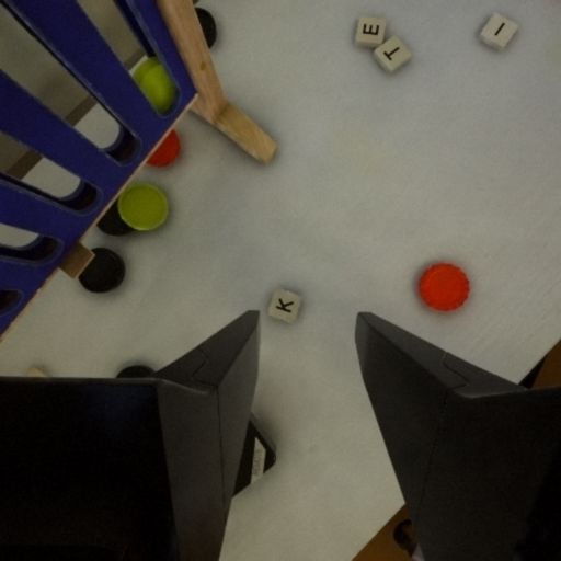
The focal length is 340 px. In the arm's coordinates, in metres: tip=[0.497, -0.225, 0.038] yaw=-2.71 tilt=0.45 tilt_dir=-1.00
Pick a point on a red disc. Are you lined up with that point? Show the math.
Red disc: pixel (447, 279)
Going straight down, the gripper lands at: (304, 316)
Error right in the picture ≈ 0.095 m
Error up in the picture ≈ 0.027 m
Picture right, in the arm's axes = (cos(yaw), sin(yaw)) = (cos(-2.71), sin(-2.71)) = (-0.908, -0.418)
Picture up, in the arm's axes = (-sin(yaw), cos(yaw)) = (0.418, -0.908)
Move = error right · picture right + error up · picture up = 0.095 · (-0.908, -0.418) + 0.027 · (0.418, -0.908) = (-0.075, -0.064) m
Target = tip + move = (0.497, -0.225) + (-0.075, -0.064) = (0.422, -0.289) m
Distance to move = √((-0.075)² + (-0.064)²) = 0.099 m
Lined up (within 0.02 m)? 0.099 ≥ 0.02, so no
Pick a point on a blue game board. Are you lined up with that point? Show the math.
Blue game board: pixel (55, 137)
Going straight down, the gripper lands at: (304, 316)
Error right in the picture ≈ -0.106 m
Error up in the picture ≈ 0.076 m
Picture right, in the arm's axes = (cos(yaw), sin(yaw)) = (cos(-2.71), sin(-2.71)) = (-0.908, -0.418)
Picture up, in the arm's axes = (-sin(yaw), cos(yaw)) = (0.418, -0.908)
Move = error right · picture right + error up · picture up = -0.106 · (-0.908, -0.418) + 0.076 · (0.418, -0.908) = (0.128, -0.025) m
Target = tip + move = (0.497, -0.225) + (0.128, -0.025) = (0.625, -0.250) m
Distance to move = √(0.128² + (-0.025)²) = 0.130 m
Lined up (within 0.02 m)? 0.130 ≥ 0.02, so no
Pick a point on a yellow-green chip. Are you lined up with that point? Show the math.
Yellow-green chip: pixel (150, 210)
Going straight down, the gripper lands at: (304, 316)
Error right in the picture ≈ -0.109 m
Error up in the picture ≈ 0.072 m
Picture right, in the arm's axes = (cos(yaw), sin(yaw)) = (cos(-2.71), sin(-2.71)) = (-0.908, -0.418)
Picture up, in the arm's axes = (-sin(yaw), cos(yaw)) = (0.418, -0.908)
Move = error right · picture right + error up · picture up = -0.109 · (-0.908, -0.418) + 0.072 · (0.418, -0.908) = (0.129, -0.020) m
Target = tip + move = (0.497, -0.225) + (0.129, -0.020) = (0.626, -0.245) m
Distance to move = √(0.129² + (-0.020)²) = 0.131 m
Lined up (within 0.02 m)? 0.131 ≥ 0.02, so no
